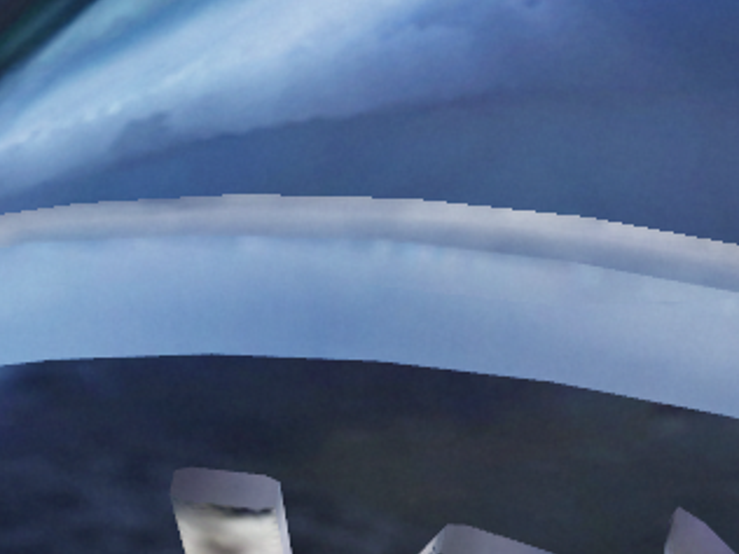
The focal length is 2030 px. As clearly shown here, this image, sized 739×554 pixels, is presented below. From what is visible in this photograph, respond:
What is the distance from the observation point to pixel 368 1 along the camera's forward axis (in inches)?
5.50

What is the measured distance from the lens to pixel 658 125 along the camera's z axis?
0.126m

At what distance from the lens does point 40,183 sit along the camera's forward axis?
0.129 metres

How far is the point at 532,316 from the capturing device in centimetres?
9.8

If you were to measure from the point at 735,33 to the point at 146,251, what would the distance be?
5.1cm

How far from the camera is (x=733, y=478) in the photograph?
0.491ft

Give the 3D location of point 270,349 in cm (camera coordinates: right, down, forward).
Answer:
(-0.5, 0.4, 10.2)

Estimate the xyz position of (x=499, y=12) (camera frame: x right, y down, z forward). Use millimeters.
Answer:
(9, -18, 137)

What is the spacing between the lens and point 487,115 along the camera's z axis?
0.414ft

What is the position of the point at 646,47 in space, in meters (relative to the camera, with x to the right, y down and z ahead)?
(0.018, -0.015, 0.133)

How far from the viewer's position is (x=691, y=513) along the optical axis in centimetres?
15.3

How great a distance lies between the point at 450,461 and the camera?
14.9cm

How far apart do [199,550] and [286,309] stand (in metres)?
0.037

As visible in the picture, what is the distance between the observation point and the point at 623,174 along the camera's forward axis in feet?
0.396
